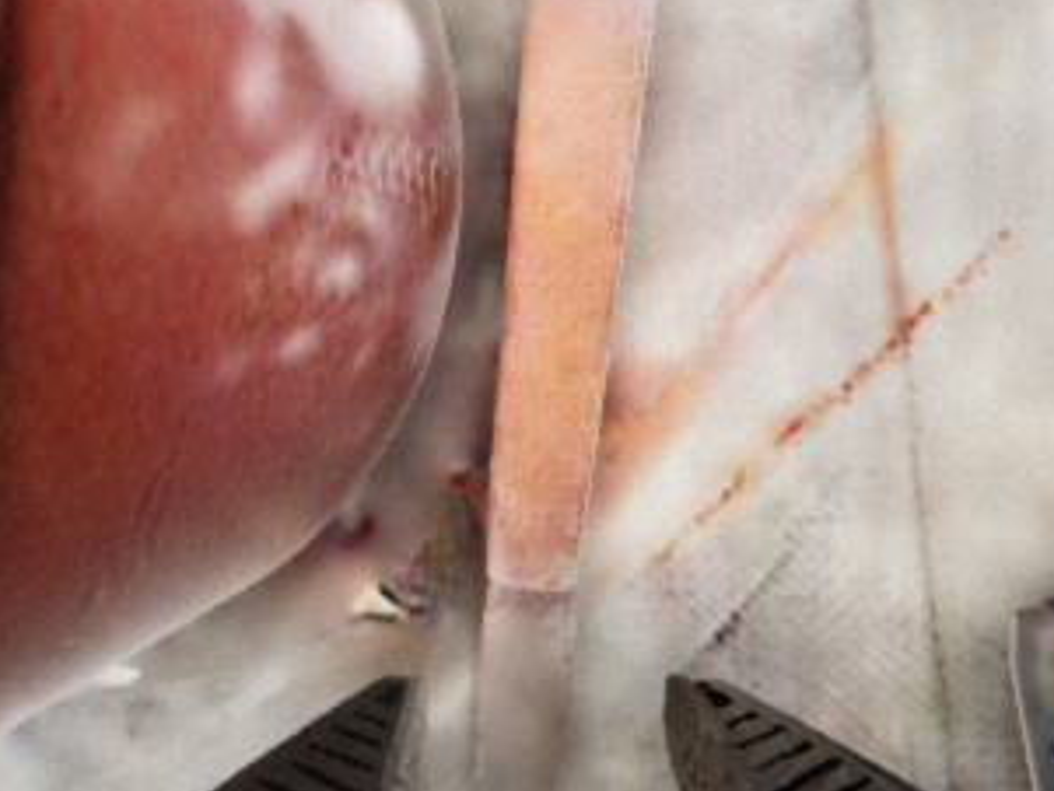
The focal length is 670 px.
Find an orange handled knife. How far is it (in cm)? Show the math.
Location: (541, 351)
Opposite edges: (493, 417), (598, 430)
Size in the image = √((598 - 493)² + (430 - 417)²) = 106 px
True size ≈ 1.8 cm
Depth = focal length × true size / size in the image = 670 × 1.8 / 106 = 11.4 cm
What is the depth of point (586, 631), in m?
0.123
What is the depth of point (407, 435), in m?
0.133
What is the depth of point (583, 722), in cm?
12.4
